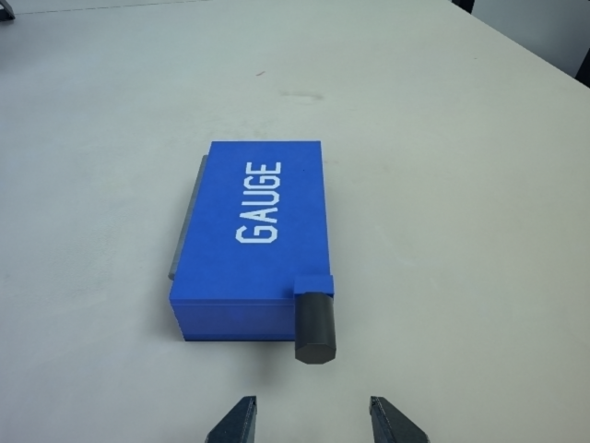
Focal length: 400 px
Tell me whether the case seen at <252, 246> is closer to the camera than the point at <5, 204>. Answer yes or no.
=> yes
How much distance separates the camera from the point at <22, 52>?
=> 395 millimeters or so.
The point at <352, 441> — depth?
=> The camera is 142 millimeters from the point at <352, 441>.
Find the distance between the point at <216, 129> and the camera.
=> Roughly 289 millimeters from the viewpoint.
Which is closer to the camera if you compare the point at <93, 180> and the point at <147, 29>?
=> The point at <93, 180> is the nearer one.
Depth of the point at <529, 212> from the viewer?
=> 224 millimeters from the camera.
